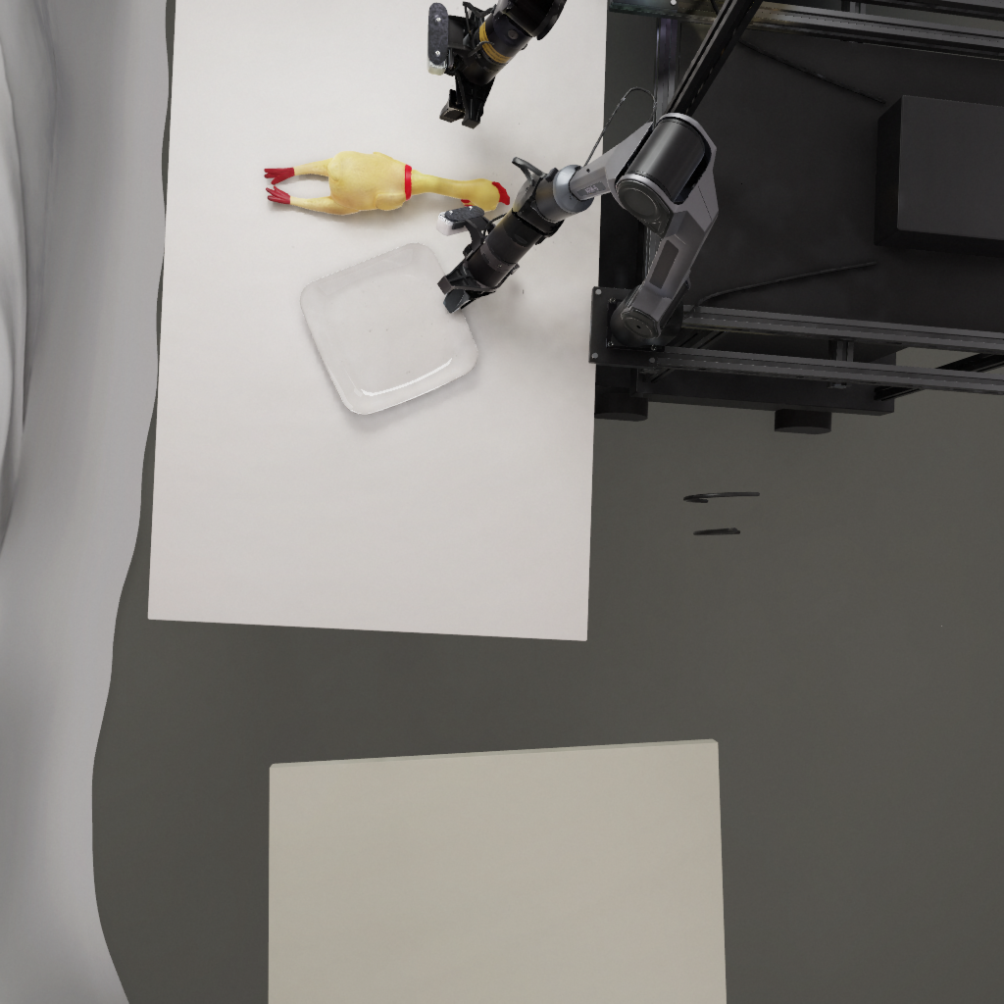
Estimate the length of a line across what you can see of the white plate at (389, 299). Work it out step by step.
Real size ≈ 23.1 cm
Opposite edges: (360, 261), (418, 396)
Size in the image = √((418 - 360)² + (396 - 261)²) = 147 px
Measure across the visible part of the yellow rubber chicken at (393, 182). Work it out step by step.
Real size ≈ 36.2 cm
Opposite edges: (270, 182), (499, 182)
Size in the image = 499 - 270 = 229 px
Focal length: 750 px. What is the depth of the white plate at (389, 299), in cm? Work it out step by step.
Distance from the camera = focal length × real size / size in the image = 750 × 23.1 / 147 = 117.9 cm
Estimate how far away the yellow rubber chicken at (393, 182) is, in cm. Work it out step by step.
Distance from the camera = focal length × real size / size in the image = 750 × 36.2 / 229 = 118.6 cm
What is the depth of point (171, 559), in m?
1.140
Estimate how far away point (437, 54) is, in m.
0.983
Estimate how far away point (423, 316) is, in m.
1.193
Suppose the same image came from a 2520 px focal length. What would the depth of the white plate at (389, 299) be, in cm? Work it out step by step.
Distance from the camera = focal length × real size / size in the image = 2520 × 23.1 / 147 = 396.0 cm
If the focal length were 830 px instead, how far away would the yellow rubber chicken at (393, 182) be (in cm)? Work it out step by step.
Distance from the camera = focal length × real size / size in the image = 830 × 36.2 / 229 = 131.2 cm
